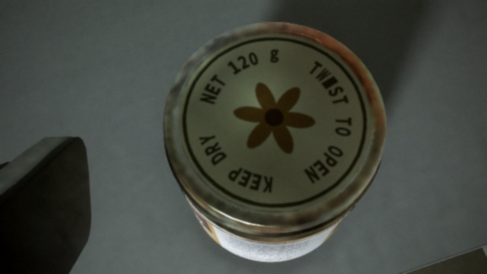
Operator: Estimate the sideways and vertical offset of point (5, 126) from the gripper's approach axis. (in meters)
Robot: 0.134 meters left, then 0.031 meters down
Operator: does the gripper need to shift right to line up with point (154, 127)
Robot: no
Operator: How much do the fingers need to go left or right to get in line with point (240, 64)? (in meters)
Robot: 0.013 meters left
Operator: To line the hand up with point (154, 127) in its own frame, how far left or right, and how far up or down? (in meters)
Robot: 0.057 meters left, then 0.031 meters down
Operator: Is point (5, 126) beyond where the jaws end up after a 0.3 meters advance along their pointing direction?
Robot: no
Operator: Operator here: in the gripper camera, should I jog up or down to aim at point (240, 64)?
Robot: up
